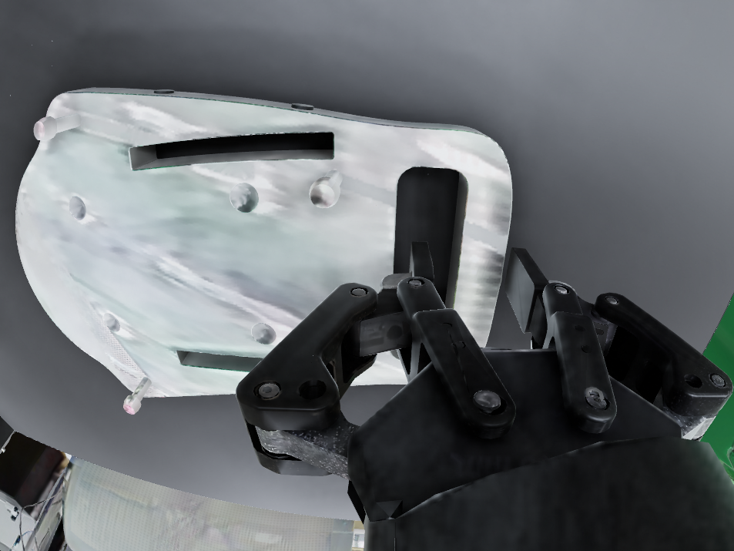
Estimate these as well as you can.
Query: Need to align with point 355,57: what's my horizontal and vertical correction? Answer in mm. Answer in JSON. Use signs: + is right and down.
Result: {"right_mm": -49, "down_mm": -89}
Query: Along the tool's pointing axis, how far past the tip is point 355,57? Answer in mm. Answer in JSON.
Result: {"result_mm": 15}
Query: Measure the sideways offset of point 224,3 from the jaws. Answer in mm. Answer in JSON. Use signs: + is right.
Result: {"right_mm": -106}
Query: For alignment with point 224,3, how much vertical motion in the tool frame does the gripper need? Answer in mm. Answer in JSON. Positive means down.
Result: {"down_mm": -121}
Query: How much more forward travel do the fingers need to be level with point 224,3? Answer in mm. Answer in JSON.
Result: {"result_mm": 15}
